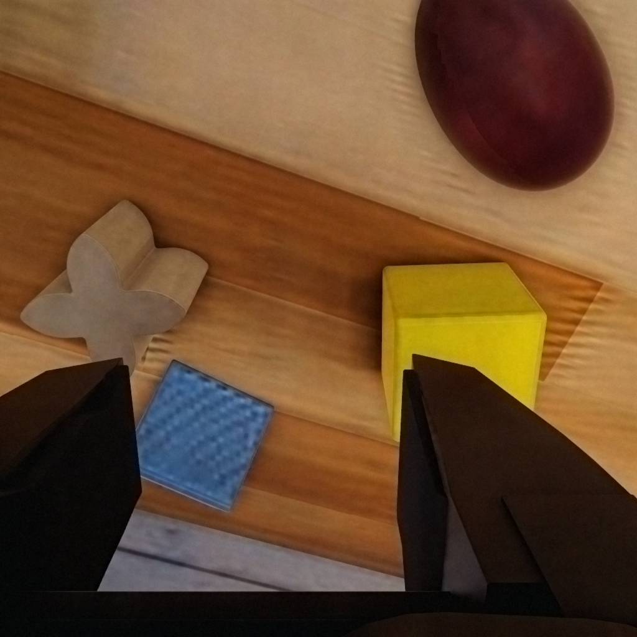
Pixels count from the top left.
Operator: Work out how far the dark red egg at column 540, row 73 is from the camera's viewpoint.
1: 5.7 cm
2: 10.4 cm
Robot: 2
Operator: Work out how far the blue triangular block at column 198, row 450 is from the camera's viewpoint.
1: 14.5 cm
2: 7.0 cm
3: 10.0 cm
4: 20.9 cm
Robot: 1
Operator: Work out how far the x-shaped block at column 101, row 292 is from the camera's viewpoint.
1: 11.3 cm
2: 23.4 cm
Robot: 1
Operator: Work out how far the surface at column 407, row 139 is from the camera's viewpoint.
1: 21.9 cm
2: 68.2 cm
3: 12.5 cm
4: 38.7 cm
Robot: 3
